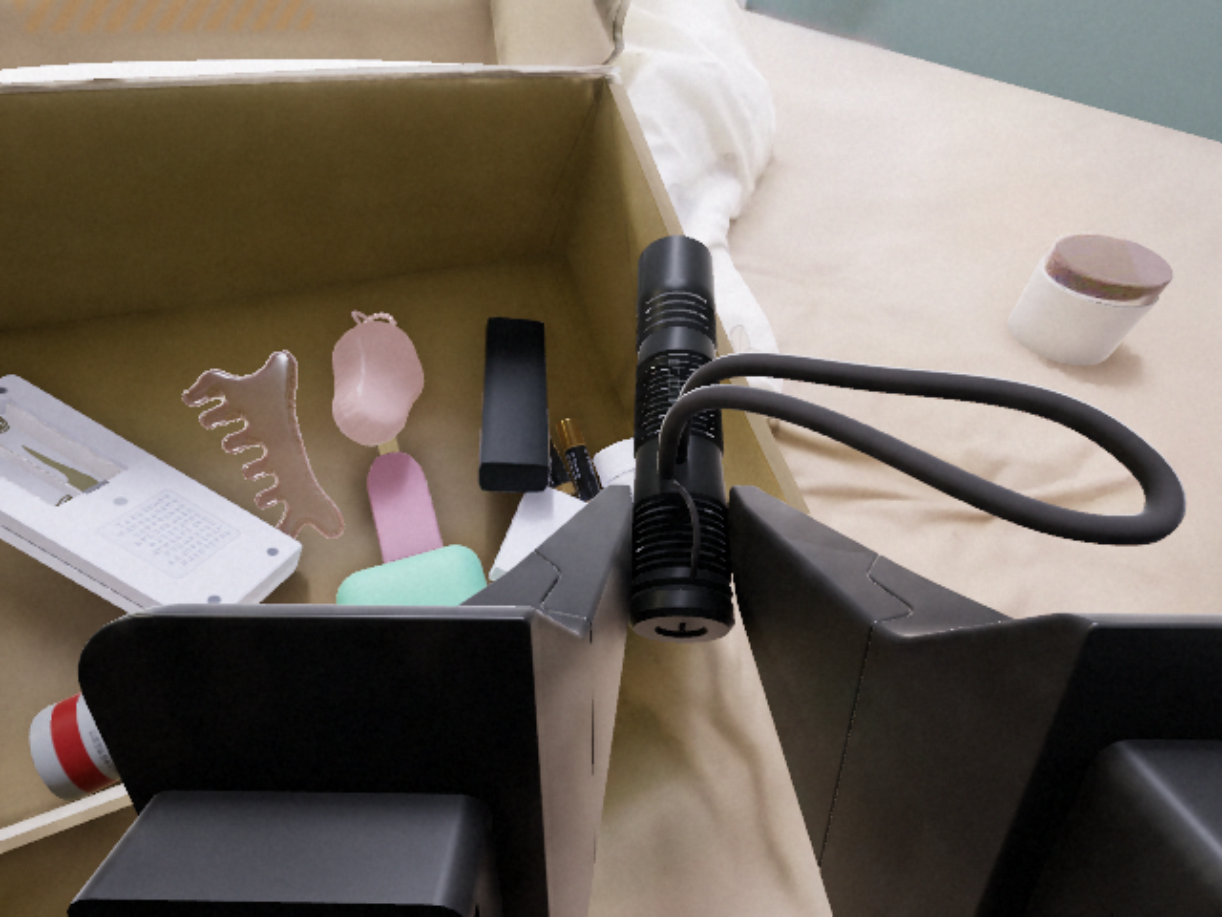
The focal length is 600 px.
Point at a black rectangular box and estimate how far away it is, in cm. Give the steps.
Position in the image: (518, 463)
Edges: (481, 405), (547, 405)
Size in pixels = 547 - 481 = 66 px
Actual size: about 2.6 cm
Depth = focal length * actual size / size in pixels = 600 * 2.6 / 66 = 23.6 cm
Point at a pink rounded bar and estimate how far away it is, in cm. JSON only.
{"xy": [413, 535], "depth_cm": 23.7}
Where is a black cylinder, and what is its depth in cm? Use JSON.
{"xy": [682, 373], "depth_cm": 11.9}
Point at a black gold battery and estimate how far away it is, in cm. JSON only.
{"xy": [585, 493], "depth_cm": 26.1}
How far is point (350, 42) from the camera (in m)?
0.322
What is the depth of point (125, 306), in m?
0.243
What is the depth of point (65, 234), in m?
0.205
